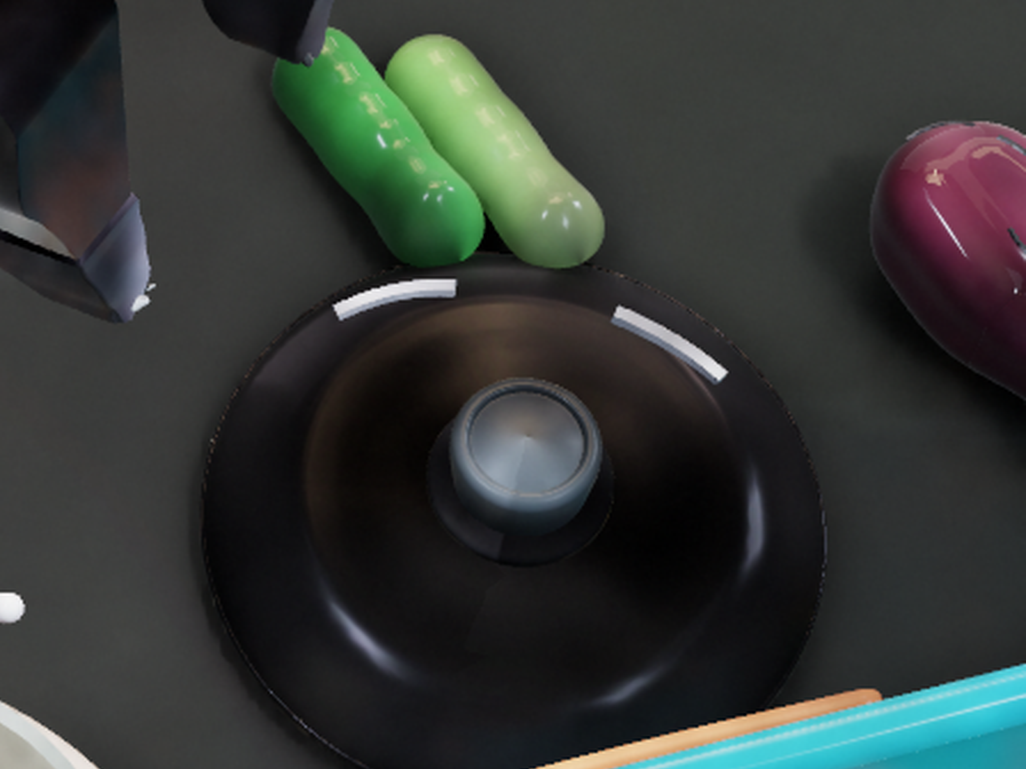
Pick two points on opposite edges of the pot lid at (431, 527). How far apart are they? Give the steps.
Physical size ≈ 11.2 cm
Edges: (208, 587), (798, 430)
Apparent size = √((798 − 208)² + (587 − 430)²) = 611 px
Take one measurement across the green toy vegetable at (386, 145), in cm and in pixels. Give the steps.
Physical size ≈ 1.9 cm
Edges: (339, 183), (416, 123)
Apparent size = √((416 − 339)² + (183 − 123)²) = 98 px
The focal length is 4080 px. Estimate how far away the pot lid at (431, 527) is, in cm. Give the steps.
Distance from the camera = focal length × physical size / apparent size = 4080 × 11.2 / 611 = 74.8 cm
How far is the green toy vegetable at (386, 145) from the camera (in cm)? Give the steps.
Distance from the camera = focal length × physical size / apparent size = 4080 × 1.9 / 98 = 79.1 cm
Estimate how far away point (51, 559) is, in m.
0.740
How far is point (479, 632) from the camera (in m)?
0.713
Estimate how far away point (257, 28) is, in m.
0.499
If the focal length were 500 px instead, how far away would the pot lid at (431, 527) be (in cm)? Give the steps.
Distance from the camera = focal length × physical size / apparent size = 500 × 11.2 / 611 = 9.2 cm
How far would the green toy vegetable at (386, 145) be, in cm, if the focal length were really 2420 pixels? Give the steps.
Distance from the camera = focal length × physical size / apparent size = 2420 × 1.9 / 98 = 46.9 cm
